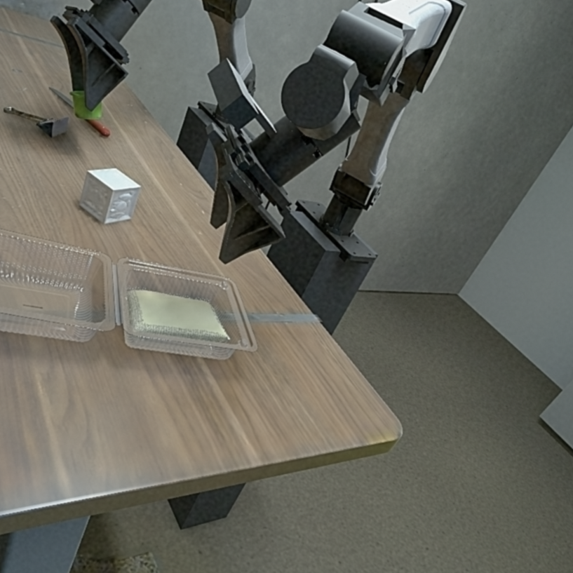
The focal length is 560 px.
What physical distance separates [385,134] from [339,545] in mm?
1200

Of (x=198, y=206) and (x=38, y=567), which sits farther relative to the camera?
(x=198, y=206)

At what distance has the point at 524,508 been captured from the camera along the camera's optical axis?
6.781 feet

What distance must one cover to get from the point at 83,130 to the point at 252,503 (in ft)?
3.60

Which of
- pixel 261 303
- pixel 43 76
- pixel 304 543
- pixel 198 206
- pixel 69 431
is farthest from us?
pixel 304 543

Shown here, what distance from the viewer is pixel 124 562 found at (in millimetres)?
1273

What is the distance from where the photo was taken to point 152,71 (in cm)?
175.3

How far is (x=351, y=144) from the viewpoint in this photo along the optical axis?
7.705ft

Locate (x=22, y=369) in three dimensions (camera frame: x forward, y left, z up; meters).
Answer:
(0.491, 0.237, -0.075)

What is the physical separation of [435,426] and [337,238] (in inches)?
58.30

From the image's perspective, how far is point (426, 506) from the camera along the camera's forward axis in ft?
6.09

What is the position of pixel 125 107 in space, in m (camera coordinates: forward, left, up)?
(1.196, 0.345, 0.381)

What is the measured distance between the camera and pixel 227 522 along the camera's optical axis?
148.0 centimetres

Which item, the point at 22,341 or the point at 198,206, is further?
the point at 198,206

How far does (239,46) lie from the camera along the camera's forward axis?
3.956 feet

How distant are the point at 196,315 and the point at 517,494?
6.354 ft

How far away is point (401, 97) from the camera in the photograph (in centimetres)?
81.2
